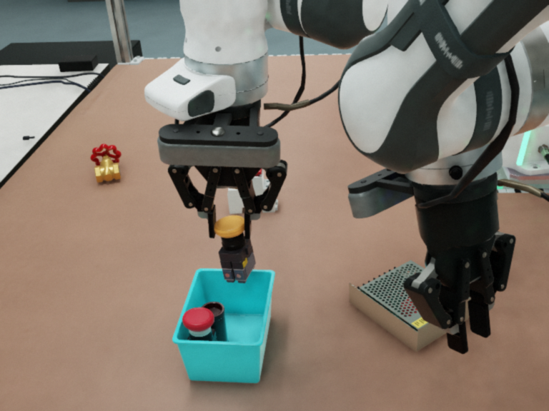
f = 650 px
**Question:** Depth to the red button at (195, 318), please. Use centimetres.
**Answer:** Close to 77.8 cm.

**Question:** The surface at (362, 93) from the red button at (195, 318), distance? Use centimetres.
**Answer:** I'd say 43.2 cm.

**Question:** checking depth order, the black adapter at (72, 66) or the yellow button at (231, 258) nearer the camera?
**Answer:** the yellow button

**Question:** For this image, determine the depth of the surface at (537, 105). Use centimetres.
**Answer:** Around 44.9 cm.

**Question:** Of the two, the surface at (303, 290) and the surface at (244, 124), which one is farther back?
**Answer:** The surface at (303, 290), by depth.

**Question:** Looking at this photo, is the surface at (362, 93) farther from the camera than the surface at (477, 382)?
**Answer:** Nope.

